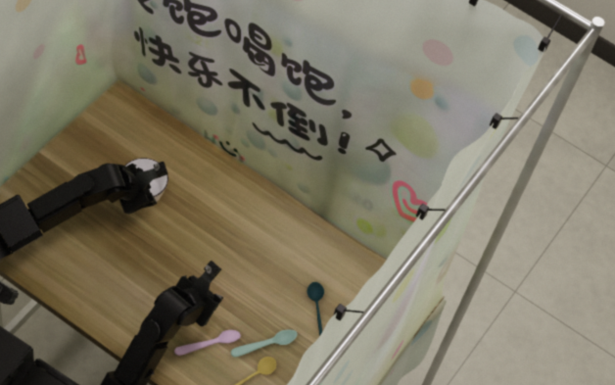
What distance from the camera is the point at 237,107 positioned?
328.0 cm

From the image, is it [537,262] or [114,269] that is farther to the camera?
[537,262]

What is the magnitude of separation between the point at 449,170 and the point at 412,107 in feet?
1.735

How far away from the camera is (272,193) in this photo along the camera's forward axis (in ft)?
11.194

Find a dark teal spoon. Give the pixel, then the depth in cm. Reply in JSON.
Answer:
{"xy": [312, 288], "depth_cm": 327.1}

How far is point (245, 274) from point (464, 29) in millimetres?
917

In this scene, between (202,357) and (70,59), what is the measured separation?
76.2cm

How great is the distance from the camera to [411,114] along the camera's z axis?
2933 mm

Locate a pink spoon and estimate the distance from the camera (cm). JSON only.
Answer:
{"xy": [229, 338], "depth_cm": 316.8}

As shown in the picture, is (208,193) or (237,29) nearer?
(237,29)

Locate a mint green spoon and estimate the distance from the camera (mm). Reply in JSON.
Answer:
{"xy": [285, 340], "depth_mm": 3194}

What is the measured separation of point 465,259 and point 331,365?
2.246 metres

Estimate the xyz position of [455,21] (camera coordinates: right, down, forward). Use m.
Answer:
(0.281, -0.325, 2.648)

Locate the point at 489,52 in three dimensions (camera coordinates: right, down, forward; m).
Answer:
(0.345, -0.266, 2.659)

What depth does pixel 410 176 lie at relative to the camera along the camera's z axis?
3086mm

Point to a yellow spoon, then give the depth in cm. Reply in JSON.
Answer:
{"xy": [263, 366], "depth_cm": 315.1}

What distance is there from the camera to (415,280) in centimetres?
273.6

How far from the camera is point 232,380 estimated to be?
3.125 m

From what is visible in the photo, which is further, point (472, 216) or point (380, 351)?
point (472, 216)

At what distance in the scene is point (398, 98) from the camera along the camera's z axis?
9.552 feet

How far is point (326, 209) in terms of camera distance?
335.4cm
